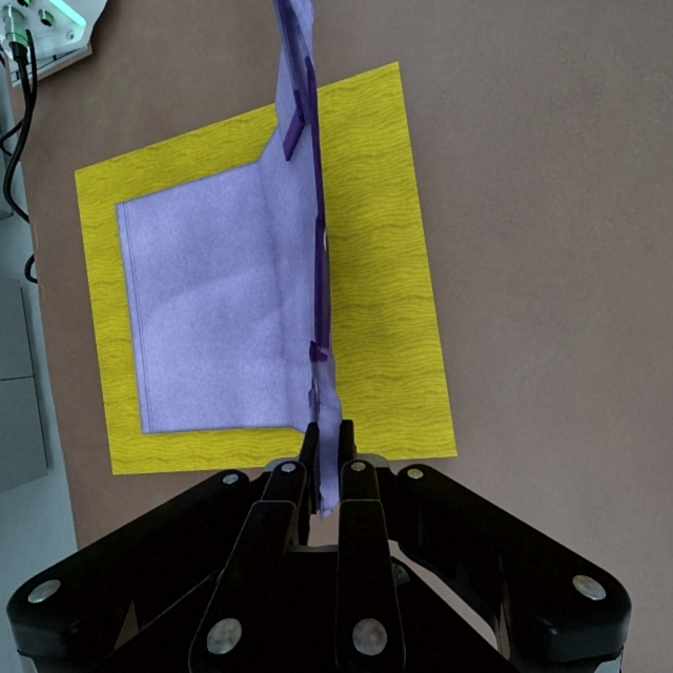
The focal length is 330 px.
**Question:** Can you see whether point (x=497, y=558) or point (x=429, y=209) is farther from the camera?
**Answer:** point (x=429, y=209)

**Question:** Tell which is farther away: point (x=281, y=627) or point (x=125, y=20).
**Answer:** point (x=125, y=20)

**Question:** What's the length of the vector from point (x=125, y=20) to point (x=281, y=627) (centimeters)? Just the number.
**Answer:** 78.8

